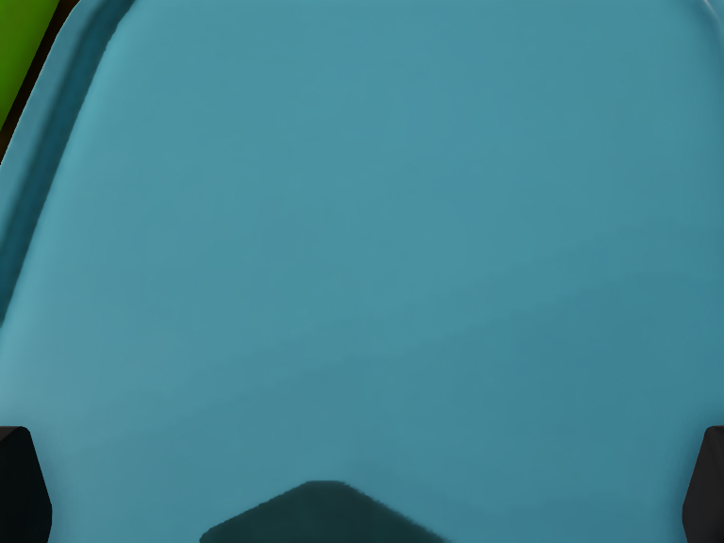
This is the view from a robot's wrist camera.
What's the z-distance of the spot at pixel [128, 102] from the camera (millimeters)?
Roughly 124 mm.
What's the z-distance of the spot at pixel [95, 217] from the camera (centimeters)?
About 11.6 cm.
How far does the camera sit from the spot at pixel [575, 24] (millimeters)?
118 mm from the camera.
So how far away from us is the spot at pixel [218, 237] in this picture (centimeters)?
Maybe 11.2 cm.
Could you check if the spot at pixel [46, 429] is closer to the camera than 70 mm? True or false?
false
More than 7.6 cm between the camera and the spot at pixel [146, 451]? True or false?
true
